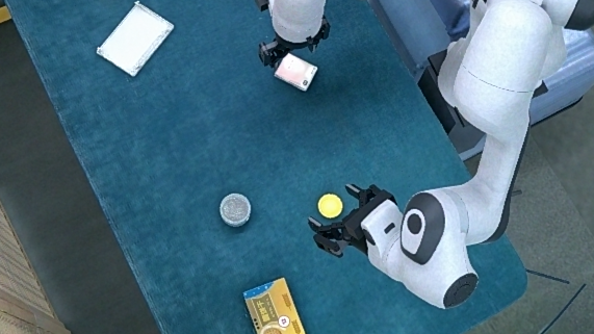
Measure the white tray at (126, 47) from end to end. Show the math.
True span ≈ 14.4 cm
Endpoints: (114, 64), (155, 13)
Apparent span = √((155 − 114)² + (64 − 13)²) = 65 px
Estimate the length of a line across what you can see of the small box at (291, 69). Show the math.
True span ≈ 7.3 cm
Endpoints: (280, 64), (311, 80)
Apparent span = √((311 − 280)² + (80 − 64)²) = 35 px
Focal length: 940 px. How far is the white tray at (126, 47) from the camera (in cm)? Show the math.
Distance = focal length × true span / apparent span = 940 × 14.4 / 65 = 208.2 cm
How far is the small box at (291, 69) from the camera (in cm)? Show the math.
Distance = focal length × true span / apparent span = 940 × 7.3 / 35 = 196.1 cm
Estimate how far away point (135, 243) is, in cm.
187.0
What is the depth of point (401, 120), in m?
1.978
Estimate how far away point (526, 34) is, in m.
1.274
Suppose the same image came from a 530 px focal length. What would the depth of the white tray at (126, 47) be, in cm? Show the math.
Distance = focal length × true span / apparent span = 530 × 14.4 / 65 = 117.4 cm
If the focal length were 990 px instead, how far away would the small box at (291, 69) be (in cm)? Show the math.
Distance = focal length × true span / apparent span = 990 × 7.3 / 35 = 206.5 cm
